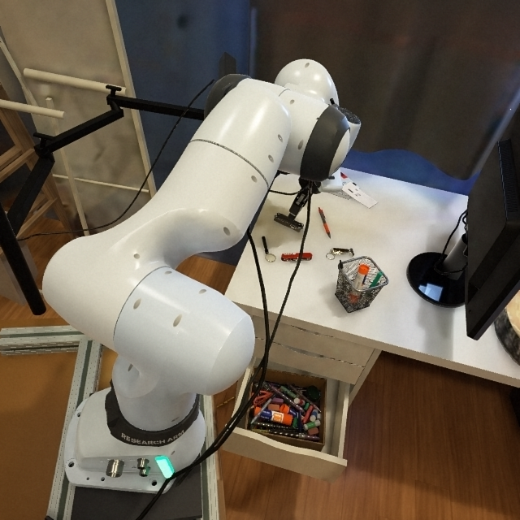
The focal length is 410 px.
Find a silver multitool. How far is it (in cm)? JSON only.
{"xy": [288, 221], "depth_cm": 126.5}
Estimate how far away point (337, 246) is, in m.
1.231
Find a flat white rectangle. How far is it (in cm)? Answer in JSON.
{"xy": [356, 192], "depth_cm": 142.7}
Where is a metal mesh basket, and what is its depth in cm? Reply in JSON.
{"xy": [341, 295], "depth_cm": 105.8}
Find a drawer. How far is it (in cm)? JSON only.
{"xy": [286, 353], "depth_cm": 117.6}
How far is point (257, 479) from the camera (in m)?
1.426
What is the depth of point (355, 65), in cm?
120.8
